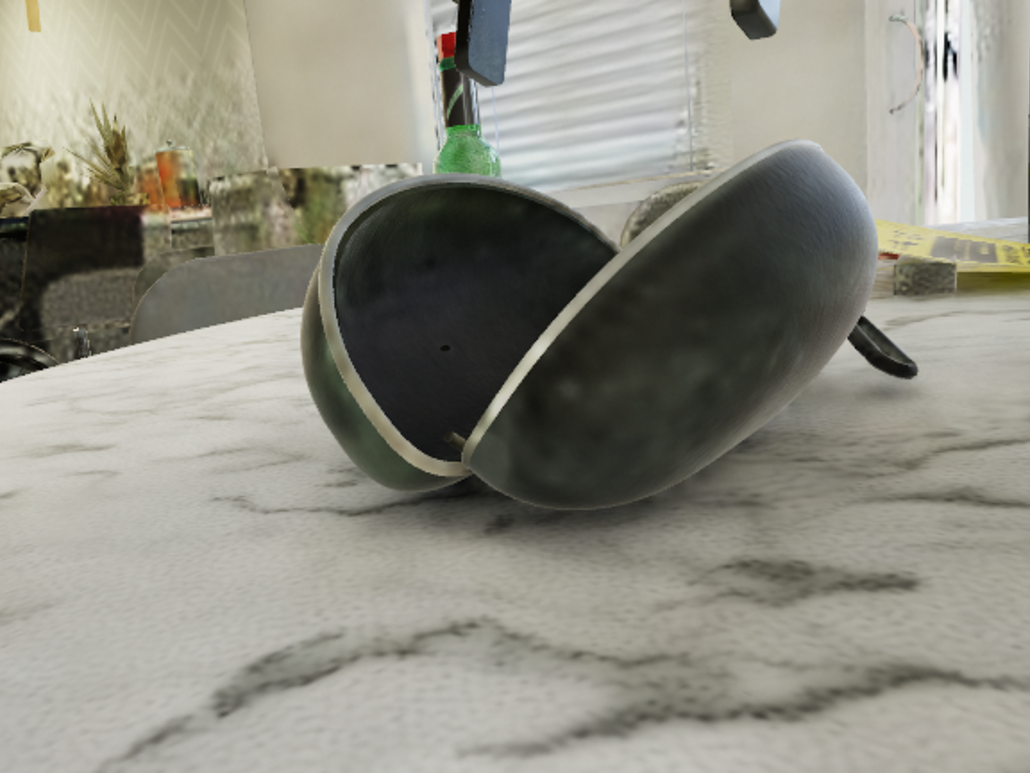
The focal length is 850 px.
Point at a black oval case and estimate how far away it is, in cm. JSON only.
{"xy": [574, 330], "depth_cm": 13.6}
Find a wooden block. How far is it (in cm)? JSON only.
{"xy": [912, 269], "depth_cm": 38.5}
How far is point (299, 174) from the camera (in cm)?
182.0
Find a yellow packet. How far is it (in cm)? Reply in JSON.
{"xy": [943, 251], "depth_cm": 40.8}
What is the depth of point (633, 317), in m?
0.14
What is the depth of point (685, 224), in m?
0.14
